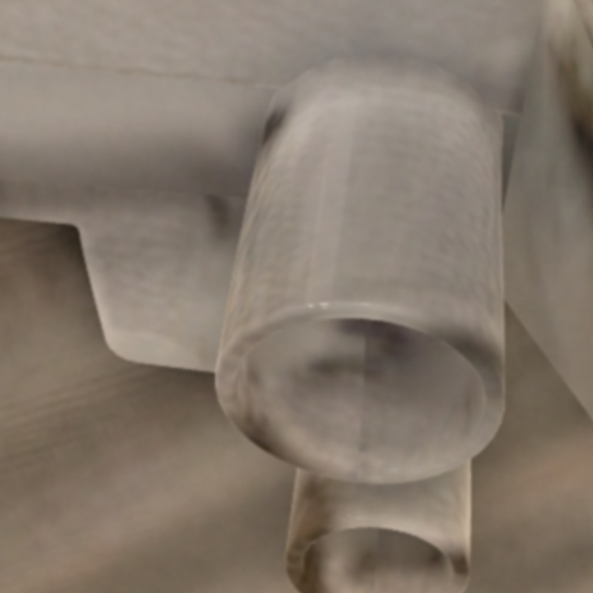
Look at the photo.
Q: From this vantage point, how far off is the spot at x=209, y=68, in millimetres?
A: 146
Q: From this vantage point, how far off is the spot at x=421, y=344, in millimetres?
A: 145
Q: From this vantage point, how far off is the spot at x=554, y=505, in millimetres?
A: 194
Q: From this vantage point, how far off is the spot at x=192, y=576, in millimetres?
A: 203
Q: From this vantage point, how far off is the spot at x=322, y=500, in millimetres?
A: 144
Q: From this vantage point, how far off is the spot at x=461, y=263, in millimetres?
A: 126
